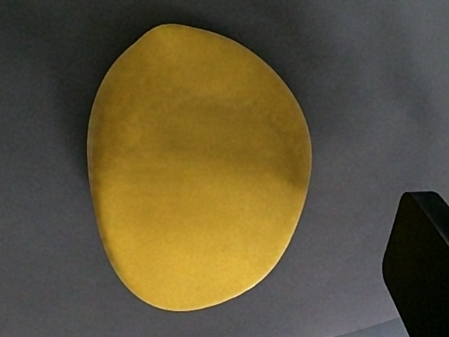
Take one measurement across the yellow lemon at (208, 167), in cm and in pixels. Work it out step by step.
Physical size: about 4.5 cm
Edge pixels: (87, 167), (311, 167)
Apparent size = 311 - 87 = 224 px
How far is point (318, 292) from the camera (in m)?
0.197
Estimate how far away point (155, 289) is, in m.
0.101
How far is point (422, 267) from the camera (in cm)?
6.5
